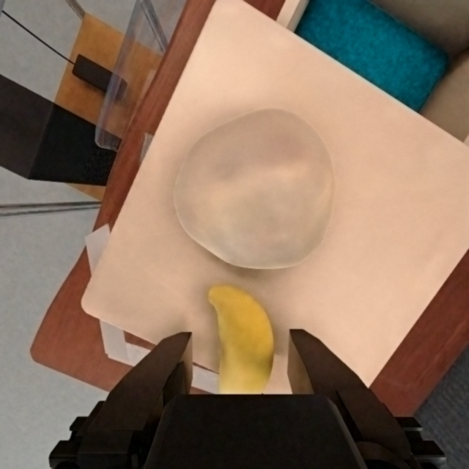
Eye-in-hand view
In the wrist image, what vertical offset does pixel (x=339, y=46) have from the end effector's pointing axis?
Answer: Up by 16.7cm
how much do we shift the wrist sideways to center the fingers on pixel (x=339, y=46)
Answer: Right by 6.4cm
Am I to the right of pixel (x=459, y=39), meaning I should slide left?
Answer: No
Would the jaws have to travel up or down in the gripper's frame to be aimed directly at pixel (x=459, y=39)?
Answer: Up
